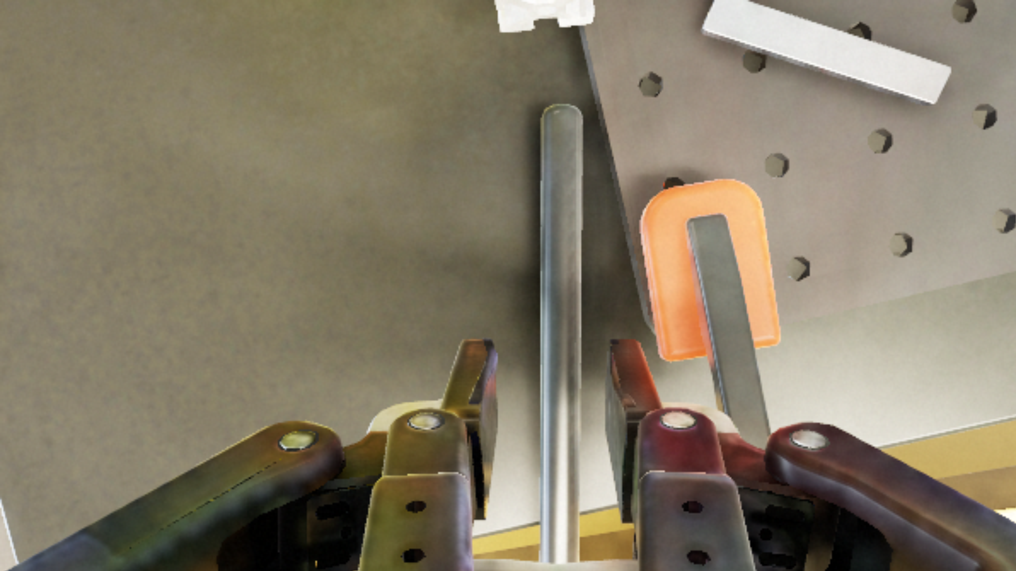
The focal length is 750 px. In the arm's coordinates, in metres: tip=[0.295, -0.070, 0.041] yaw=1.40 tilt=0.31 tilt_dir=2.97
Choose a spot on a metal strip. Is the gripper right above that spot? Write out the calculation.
Metal strip: pixel (762, 28)
Where the gripper would land: (551, 369)
Gap right in the picture ≈ 0.049 m
Gap up in the picture ≈ 0.081 m
Picture right, in the arm's axes = (cos(yaw), sin(yaw)) = (cos(1.40), sin(1.40)) = (0.170, 0.985)
Picture up, in the arm's axes = (-sin(yaw), cos(yaw)) = (-0.985, 0.170)
Move = gap right × picture right + gap up × picture up = 0.049 × (0.170, 0.985) + 0.081 × (-0.985, 0.170) = (-0.071, 0.062) m
New position = tip + move = (0.295, -0.070) + (-0.071, 0.062) = (0.224, -0.008) m
Length of the move = √((-0.071)² + 0.062²) = 0.094 m
Lined up (within 0.02 m)? 0.094 ≥ 0.02, so no
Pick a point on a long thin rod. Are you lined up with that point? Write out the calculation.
Long thin rod: pixel (553, 297)
Where the gripper would land: (551, 369)
Gap right in the picture ≈ 0.001 m
Gap up in the picture ≈ 0.017 m
Picture right, in the arm's axes = (cos(yaw), sin(yaw)) = (cos(1.40), sin(1.40)) = (0.170, 0.985)
Picture up, in the arm's axes = (-sin(yaw), cos(yaw)) = (-0.985, 0.170)
Move = gap right × picture right + gap up × picture up = 0.001 × (0.170, 0.985) + 0.017 × (-0.985, 0.170) = (-0.017, 0.004) m
New position = tip + move = (0.295, -0.070) + (-0.017, 0.004) = (0.278, -0.066) m
Length of the move = √((-0.017)² + 0.004²) = 0.017 m
Lined up (within 0.02 m)? 0.017 < 0.02, so yes
